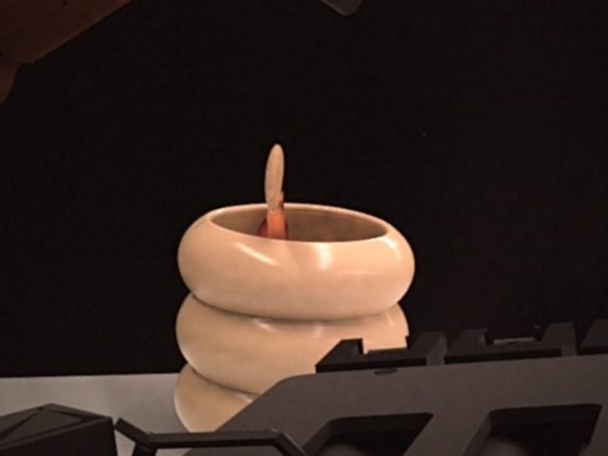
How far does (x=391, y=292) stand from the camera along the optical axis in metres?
0.602

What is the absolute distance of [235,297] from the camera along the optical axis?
58.9 cm

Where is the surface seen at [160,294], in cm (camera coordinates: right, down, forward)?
(-18.1, 8.3, 176.3)

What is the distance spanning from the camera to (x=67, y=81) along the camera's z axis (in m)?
1.699

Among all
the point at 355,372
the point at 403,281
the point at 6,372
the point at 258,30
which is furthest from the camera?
the point at 6,372

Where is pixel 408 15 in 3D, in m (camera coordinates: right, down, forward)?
(0.126, -0.254, 1.682)

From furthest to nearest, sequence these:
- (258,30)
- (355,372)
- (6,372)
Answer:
(6,372) > (258,30) > (355,372)

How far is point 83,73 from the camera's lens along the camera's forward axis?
1.701 meters

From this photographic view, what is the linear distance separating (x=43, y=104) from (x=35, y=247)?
0.590 ft

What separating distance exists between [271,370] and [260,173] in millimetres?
1120

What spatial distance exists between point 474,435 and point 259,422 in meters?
0.048

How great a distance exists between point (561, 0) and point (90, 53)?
57.6 centimetres

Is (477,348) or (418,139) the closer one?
(477,348)

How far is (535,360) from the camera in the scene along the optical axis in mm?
289

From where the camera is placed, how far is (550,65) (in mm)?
1724

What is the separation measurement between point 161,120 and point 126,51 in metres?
0.093

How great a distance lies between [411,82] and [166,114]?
30.1cm

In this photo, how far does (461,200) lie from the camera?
1745 mm

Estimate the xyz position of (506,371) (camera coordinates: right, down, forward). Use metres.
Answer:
(0.041, 0.029, 0.282)

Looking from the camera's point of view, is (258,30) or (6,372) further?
(6,372)

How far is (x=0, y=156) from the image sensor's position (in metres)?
1.729

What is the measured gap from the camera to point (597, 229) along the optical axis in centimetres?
178.9
